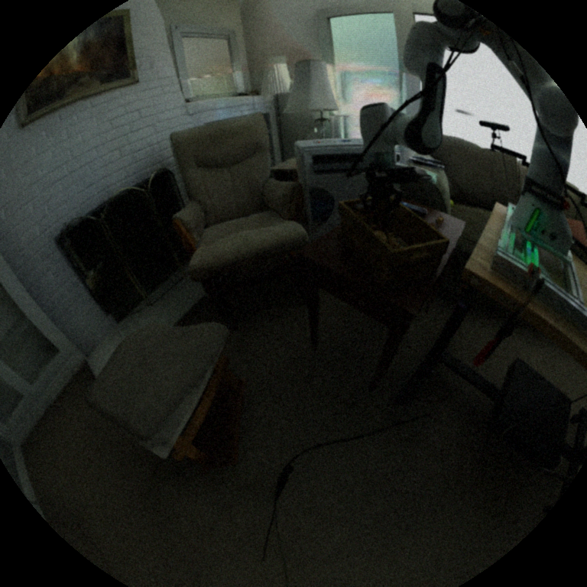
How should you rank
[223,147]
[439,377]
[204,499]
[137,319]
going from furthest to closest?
[137,319], [223,147], [439,377], [204,499]

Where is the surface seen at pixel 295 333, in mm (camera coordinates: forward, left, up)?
(1186, -10, -207)

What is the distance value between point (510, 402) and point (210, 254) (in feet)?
4.551

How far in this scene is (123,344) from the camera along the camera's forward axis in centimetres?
66.0

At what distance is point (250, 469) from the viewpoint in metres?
0.714

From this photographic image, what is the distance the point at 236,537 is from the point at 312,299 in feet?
3.213

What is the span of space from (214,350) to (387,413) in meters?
0.729

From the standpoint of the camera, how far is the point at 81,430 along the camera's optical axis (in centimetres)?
76.5

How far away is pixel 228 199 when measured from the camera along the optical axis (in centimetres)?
120.8

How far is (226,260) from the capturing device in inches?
35.89

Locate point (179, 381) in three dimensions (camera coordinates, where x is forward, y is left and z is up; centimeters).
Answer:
(57.5, 32.4, -25.2)

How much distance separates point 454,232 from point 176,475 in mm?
1499

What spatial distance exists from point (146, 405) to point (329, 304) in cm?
104.3

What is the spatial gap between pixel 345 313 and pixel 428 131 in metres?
0.996

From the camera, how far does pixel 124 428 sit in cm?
45.1

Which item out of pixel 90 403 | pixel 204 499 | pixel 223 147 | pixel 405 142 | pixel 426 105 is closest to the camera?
pixel 426 105

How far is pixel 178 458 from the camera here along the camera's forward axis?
536 millimetres

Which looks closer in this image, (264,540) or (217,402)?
(264,540)

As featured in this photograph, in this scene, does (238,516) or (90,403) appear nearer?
(90,403)

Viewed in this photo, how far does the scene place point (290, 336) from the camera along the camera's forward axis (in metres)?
1.176

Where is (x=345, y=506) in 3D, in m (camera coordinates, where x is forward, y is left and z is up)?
(0.574, -0.187, -0.771)

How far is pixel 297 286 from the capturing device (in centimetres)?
132.7
